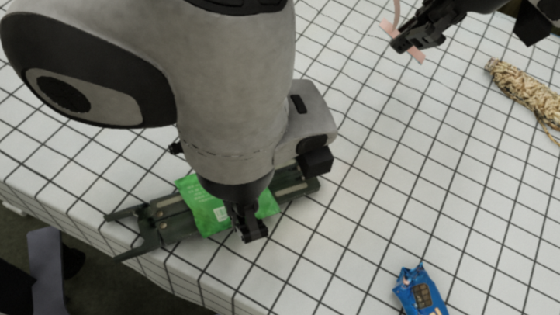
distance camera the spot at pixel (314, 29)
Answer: 73.9 cm, roughly.
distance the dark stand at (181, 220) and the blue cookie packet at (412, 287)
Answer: I'd say 29.0 cm.
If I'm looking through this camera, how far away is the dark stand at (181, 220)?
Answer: 54.2 cm.
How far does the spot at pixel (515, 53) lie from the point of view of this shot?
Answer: That's 73.7 cm.
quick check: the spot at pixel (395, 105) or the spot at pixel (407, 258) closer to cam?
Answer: Closer: the spot at pixel (407, 258)
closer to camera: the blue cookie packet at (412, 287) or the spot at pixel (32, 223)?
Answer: It's the blue cookie packet at (412, 287).
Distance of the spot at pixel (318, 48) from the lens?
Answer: Depth: 71.8 cm.
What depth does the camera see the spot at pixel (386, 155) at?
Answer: 61.8 cm.
